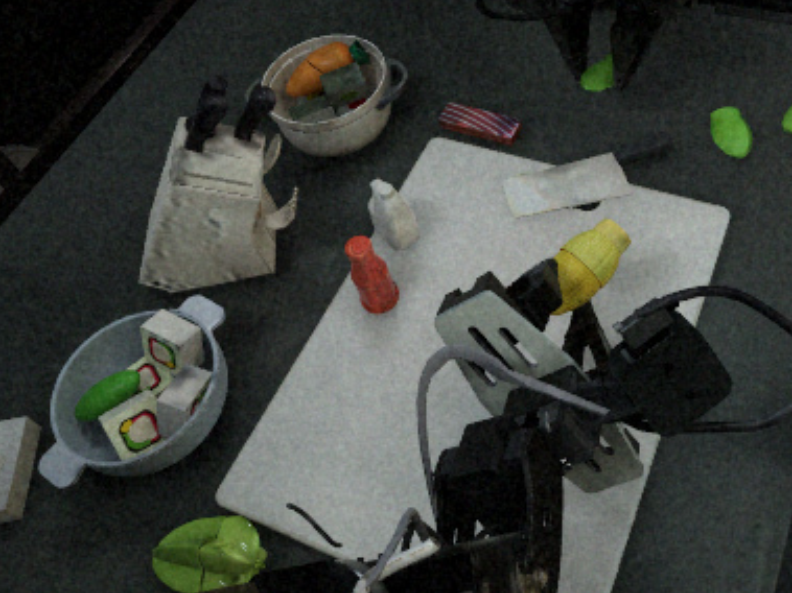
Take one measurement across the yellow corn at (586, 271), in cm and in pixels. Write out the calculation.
Real size ≈ 3.8 cm
Edge pixels: (564, 246), (601, 287)
Size in pixels = √((601 - 564)² + (287 - 246)²) = 55 px
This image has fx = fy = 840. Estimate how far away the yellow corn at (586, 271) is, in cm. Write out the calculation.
Distance from the camera = focal length · real size / size in pixels = 840 · 3.8 / 55 = 58.0 cm
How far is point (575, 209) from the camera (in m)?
0.71
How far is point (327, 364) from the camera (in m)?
0.64
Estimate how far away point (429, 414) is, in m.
0.61
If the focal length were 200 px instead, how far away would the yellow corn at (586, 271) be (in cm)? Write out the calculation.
Distance from the camera = focal length · real size / size in pixels = 200 · 3.8 / 55 = 13.8 cm
